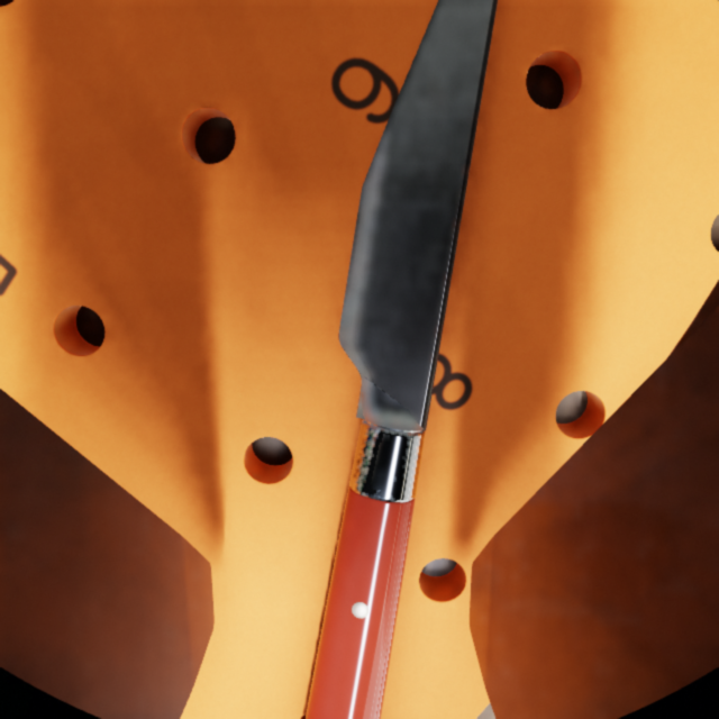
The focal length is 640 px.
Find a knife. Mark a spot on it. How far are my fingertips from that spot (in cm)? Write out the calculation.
Where the fingertips would meet: pixel (341, 591), depth ~ 10.4 cm
Knife: pixel (436, 139), depth ~ 10.3 cm
Forward = object depth - fingertip depth = 10.3 - 10.4 = -0.1 cm
Right of the fingertips ~ 1.5 cm
Down from the fingertips ~ -7.3 cm
Total distance = sqrt(forward**2 + right**2 + down**2) = sqrt((-0.1)**2 + 1.5**2 + (-7.3)**2) = 7.5 cm
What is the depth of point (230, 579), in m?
0.119
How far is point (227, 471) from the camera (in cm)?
11.5
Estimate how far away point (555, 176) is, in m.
0.105
